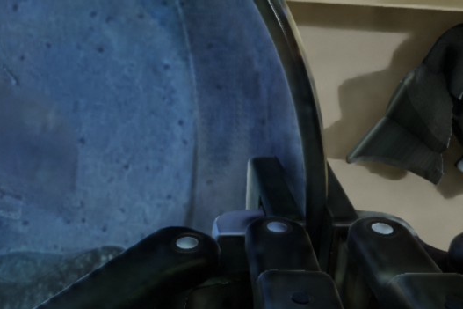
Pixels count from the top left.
How far must the arm move sideways so the gripper is aligned with the crumpled black cloth @ (429, 121)? I need it in inches. Reply in plain English.
Answer:
Looks like 6.1 in to the right.
How far in the gripper's pointing direction does the crumpled black cloth @ (429, 121) lie beyond the fingertips? I need it in inches. Reply in plain English.
Answer:
11.1 in more.
